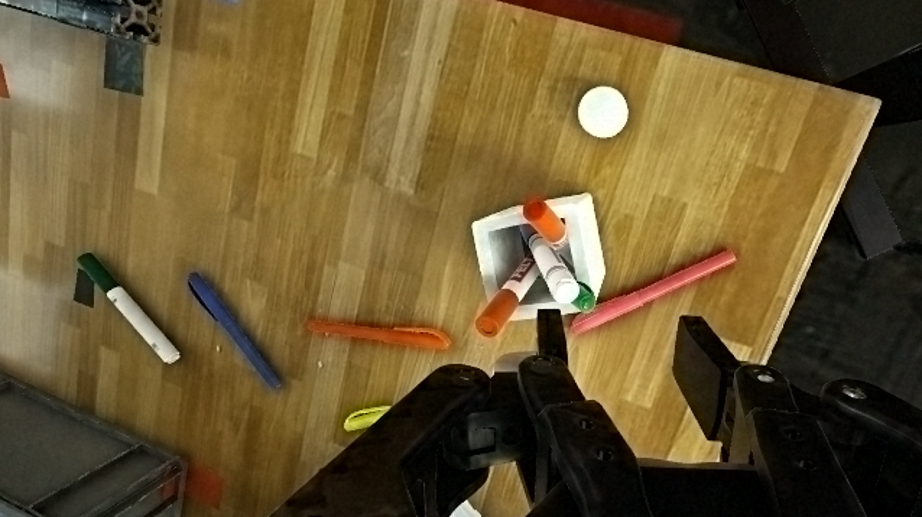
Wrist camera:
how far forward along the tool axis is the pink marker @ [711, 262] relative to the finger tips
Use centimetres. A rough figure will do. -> 21
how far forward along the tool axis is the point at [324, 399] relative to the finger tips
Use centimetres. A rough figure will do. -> 27
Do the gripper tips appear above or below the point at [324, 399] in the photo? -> above
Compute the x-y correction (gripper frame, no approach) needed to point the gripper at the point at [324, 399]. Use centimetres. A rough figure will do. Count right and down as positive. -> -23, 20
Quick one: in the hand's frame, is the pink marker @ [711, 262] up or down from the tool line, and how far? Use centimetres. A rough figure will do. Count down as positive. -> 4
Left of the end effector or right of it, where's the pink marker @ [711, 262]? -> right
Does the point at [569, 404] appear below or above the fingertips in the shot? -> below
